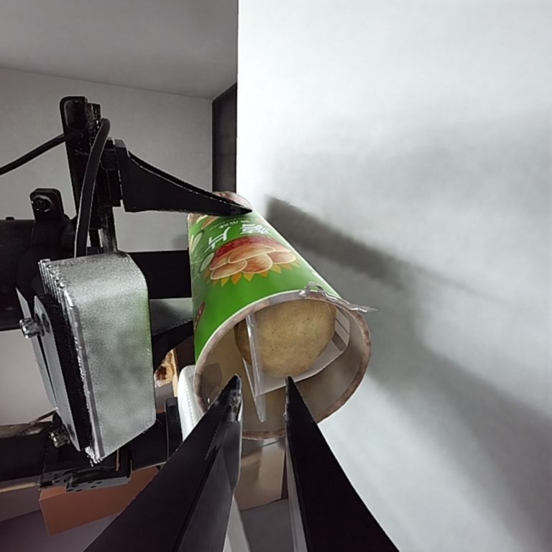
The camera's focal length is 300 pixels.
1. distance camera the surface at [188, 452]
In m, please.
0.073 m.
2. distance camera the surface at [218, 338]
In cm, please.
9.5 cm.
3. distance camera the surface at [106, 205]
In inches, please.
5.9 in.
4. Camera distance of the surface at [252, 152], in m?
0.312 m.
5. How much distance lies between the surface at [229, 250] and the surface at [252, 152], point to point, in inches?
8.2 in.
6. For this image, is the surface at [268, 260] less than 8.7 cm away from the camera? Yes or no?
No.
